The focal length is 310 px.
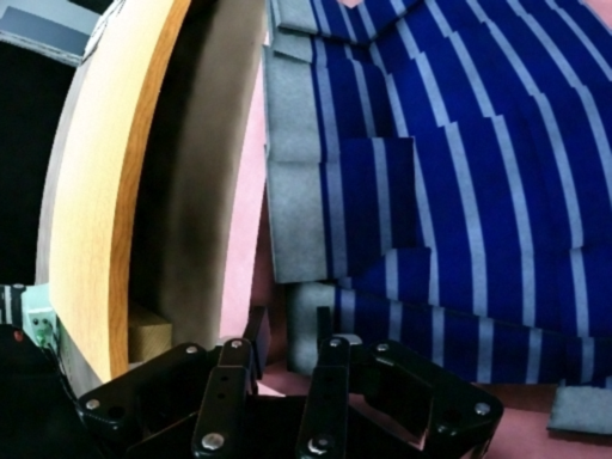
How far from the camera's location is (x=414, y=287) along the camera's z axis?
0.513 ft

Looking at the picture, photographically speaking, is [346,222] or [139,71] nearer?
[346,222]

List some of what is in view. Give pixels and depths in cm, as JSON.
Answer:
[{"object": "board", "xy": [127, 41], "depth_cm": 30.0}]

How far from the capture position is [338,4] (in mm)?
176

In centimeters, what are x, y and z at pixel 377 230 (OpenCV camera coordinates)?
(3.8, 0.0, 16.1)

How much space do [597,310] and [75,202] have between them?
0.492 meters

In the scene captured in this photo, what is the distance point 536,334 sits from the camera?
110 millimetres

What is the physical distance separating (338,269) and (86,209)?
291mm

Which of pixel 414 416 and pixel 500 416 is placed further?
pixel 414 416

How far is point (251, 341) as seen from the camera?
4.86 inches

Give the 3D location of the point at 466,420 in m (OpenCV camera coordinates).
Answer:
(0.044, 0.052, 0.064)

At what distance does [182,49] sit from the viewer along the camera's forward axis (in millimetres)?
366

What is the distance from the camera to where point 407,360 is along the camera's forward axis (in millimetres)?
98

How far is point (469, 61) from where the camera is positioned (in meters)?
0.136

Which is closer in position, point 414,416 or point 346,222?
point 414,416

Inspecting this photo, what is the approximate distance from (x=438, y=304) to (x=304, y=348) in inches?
3.10

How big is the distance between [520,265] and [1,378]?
1118mm

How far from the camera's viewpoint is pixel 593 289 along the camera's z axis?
0.312 ft
